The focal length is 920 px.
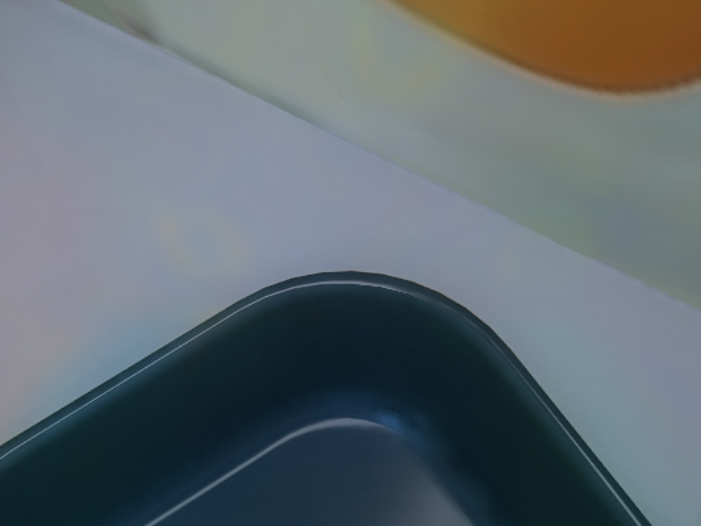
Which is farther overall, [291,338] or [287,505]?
[287,505]

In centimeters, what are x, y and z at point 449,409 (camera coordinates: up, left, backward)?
(-4.2, -2.8, -26.3)

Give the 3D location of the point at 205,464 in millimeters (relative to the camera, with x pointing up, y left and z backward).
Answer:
(-60, 43, -274)

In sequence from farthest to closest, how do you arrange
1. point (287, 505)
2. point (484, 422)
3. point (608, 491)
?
point (287, 505) > point (484, 422) > point (608, 491)

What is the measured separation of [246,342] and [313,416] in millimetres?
49

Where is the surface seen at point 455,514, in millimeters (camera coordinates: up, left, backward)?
(-74, -31, -269)

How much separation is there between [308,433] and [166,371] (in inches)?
2.55

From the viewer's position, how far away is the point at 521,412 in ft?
0.749

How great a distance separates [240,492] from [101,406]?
6.5cm

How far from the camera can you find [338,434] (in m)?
0.280

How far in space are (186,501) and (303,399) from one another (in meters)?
0.046

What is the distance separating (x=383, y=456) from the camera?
10.89 inches

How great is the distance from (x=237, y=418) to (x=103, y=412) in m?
0.051

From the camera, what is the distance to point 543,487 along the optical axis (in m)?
0.236

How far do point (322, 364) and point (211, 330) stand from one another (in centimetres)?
4.6

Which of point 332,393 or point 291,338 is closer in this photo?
point 291,338

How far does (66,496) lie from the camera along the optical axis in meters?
0.244

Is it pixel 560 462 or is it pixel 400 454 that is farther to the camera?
pixel 400 454

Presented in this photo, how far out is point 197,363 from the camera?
236 mm

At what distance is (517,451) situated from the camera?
24.0cm

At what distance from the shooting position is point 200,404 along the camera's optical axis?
251mm

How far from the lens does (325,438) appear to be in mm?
279

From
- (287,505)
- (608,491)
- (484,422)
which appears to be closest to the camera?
(608,491)
